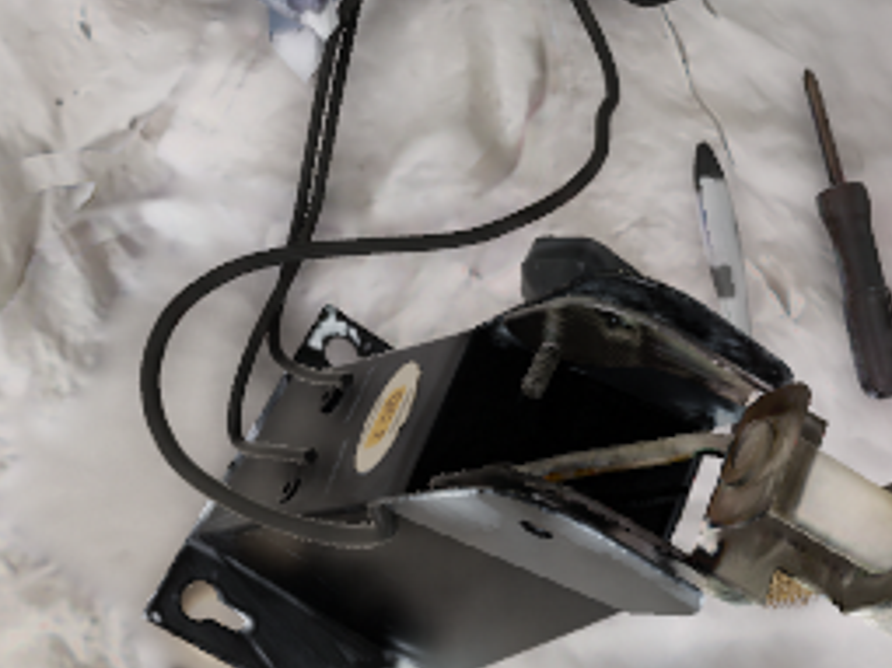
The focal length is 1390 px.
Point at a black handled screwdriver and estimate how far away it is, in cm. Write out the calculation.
Position in the image: (858, 274)
Endpoints: (811, 70), (889, 397)
Span in the image = sqrt((889 - 811)**2 + (397 - 70)**2) = 336 px
Physical span ~ 13.3 cm
Depth = focal length * physical span / span in the image = 1390 * 13.3 / 336 = 55.0 cm
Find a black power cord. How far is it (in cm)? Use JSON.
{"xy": [271, 515], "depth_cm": 33.0}
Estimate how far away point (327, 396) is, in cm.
36.8
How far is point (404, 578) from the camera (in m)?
0.35
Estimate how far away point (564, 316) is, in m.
0.30
